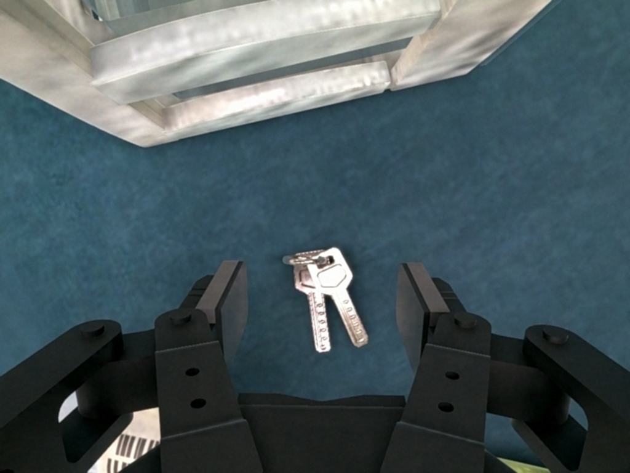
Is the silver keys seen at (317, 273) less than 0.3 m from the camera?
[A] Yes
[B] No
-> [A] Yes
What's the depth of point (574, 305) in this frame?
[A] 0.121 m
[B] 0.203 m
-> [B] 0.203 m
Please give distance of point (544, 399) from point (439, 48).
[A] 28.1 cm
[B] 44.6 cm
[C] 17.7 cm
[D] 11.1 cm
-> [D] 11.1 cm
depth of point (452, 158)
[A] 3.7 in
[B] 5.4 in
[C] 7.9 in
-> [C] 7.9 in
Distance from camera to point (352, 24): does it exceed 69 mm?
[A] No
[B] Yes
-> [B] Yes
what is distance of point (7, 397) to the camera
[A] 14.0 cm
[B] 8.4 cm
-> [B] 8.4 cm
